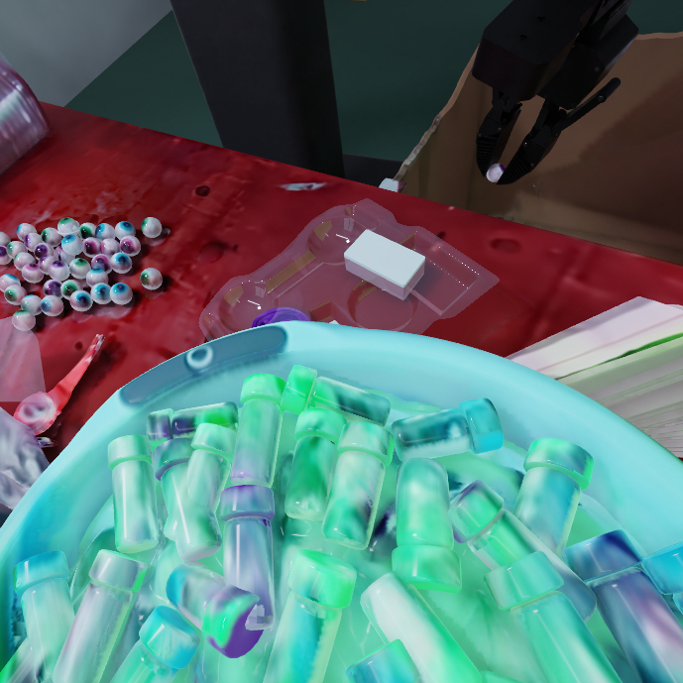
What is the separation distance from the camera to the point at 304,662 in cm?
13.6

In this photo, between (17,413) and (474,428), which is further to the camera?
(17,413)

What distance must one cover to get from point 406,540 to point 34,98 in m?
0.627

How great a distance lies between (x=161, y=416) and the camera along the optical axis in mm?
200

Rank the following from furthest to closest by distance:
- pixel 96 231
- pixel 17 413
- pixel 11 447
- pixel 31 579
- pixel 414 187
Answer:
pixel 414 187, pixel 96 231, pixel 17 413, pixel 11 447, pixel 31 579

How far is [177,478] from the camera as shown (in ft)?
0.594

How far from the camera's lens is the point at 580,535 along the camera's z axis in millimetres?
184

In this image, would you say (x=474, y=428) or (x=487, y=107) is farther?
(x=487, y=107)

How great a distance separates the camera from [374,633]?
147 mm

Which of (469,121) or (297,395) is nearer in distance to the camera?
(297,395)

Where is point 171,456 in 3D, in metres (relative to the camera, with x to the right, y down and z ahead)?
(-0.072, 0.049, 0.185)

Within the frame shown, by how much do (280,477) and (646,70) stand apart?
73.4cm

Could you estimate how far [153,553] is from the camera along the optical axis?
0.185 metres

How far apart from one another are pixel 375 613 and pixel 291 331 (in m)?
0.125

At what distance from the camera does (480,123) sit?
0.780 m

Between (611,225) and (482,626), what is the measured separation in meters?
0.839

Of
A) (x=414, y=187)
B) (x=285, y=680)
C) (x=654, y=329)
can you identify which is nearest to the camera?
(x=285, y=680)

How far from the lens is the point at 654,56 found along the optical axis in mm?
650

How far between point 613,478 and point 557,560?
49 mm

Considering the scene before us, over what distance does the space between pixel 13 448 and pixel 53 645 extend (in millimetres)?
177

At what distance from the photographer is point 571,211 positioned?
2.789 feet

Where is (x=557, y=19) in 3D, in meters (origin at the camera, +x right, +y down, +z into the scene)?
(0.132, -0.202, 0.331)

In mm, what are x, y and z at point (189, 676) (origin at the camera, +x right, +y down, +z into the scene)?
(-56, 123, 156)
